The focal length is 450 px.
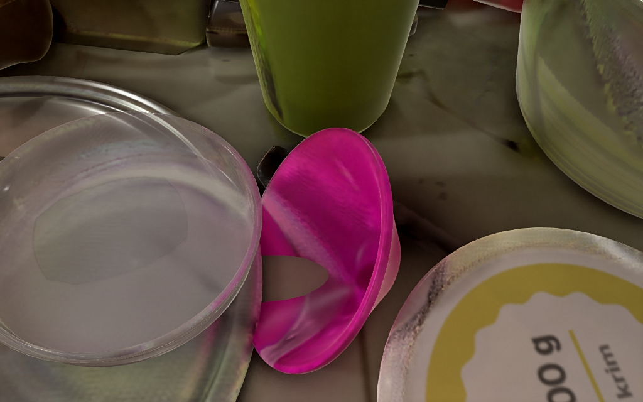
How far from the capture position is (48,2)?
0.816 ft

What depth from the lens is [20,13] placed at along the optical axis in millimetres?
227

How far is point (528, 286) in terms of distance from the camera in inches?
5.53

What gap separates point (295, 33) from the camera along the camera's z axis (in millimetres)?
167

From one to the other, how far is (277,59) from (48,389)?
14.8 centimetres

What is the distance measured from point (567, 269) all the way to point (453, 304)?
0.04 metres

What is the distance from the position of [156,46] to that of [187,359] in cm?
18.6

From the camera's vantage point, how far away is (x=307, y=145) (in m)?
0.18

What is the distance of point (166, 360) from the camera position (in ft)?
0.54

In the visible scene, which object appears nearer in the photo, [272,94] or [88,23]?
[272,94]

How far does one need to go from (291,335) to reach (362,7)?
0.12 metres

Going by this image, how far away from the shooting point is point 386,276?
13.9cm

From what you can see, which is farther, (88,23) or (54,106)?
(88,23)

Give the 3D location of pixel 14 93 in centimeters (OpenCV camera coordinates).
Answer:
(-16.0, -5.6, 23.3)

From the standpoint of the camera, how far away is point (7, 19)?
22.4cm

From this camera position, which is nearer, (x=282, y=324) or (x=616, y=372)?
(x=616, y=372)

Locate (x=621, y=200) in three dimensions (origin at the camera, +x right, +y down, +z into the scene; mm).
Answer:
(134, 0, 200)

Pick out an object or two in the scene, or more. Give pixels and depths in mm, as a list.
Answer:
- clear round plastic container (83, 228): 184 mm
- small pink plastic cup (357, 236): 193 mm
